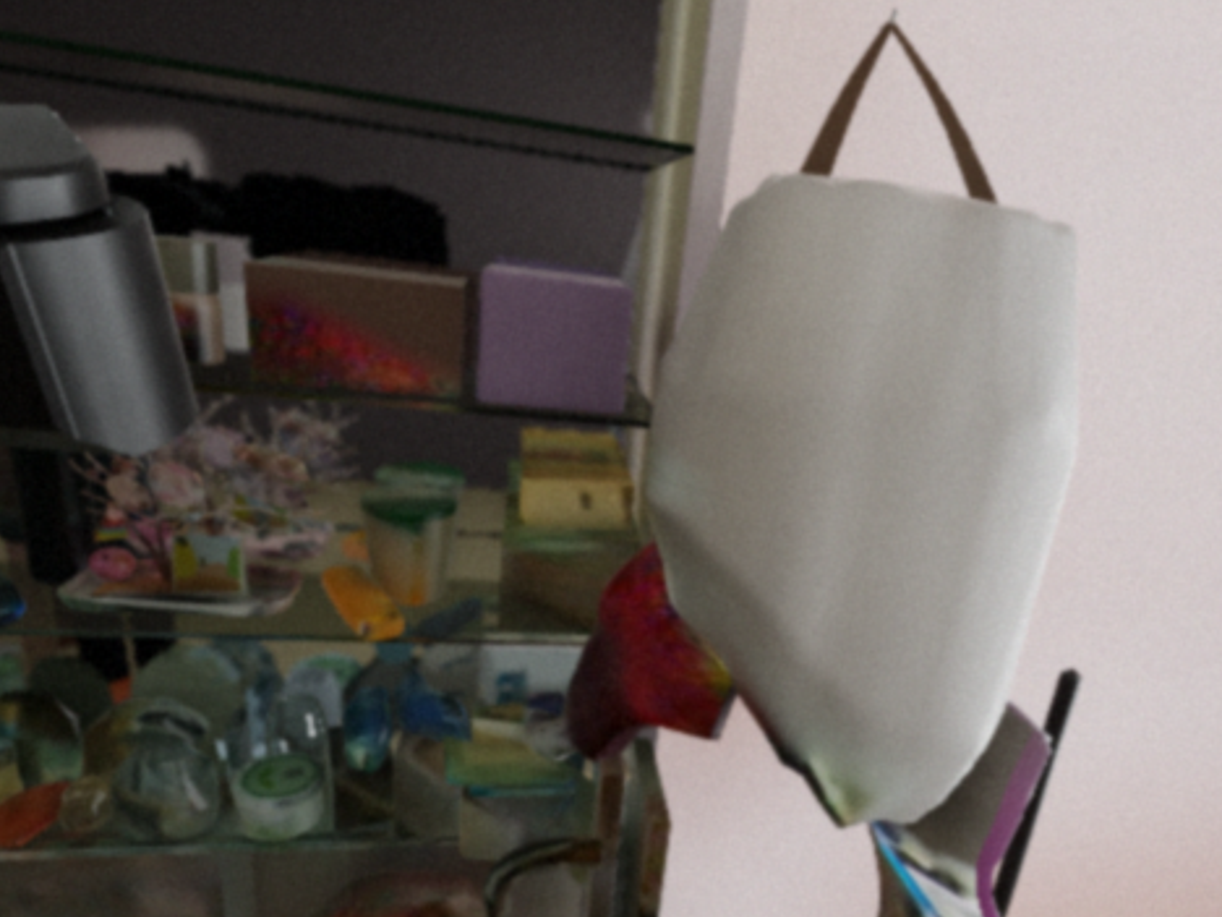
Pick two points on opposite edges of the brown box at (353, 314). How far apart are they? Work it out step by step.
Physical span: about 11.9 cm
Edges: (348, 388), (358, 266)
Apparent span = sqrt((358 - 348)^2 + (388 - 266)^2) = 122 px
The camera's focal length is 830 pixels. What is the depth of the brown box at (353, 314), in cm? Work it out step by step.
Depth = focal length * physical span / apparent span = 830 * 11.9 / 122 = 81.0 cm
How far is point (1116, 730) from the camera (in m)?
1.168
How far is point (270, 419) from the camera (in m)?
0.947
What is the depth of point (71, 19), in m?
0.783
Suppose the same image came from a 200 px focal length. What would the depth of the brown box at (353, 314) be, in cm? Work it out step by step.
Depth = focal length * physical span / apparent span = 200 * 11.9 / 122 = 19.5 cm
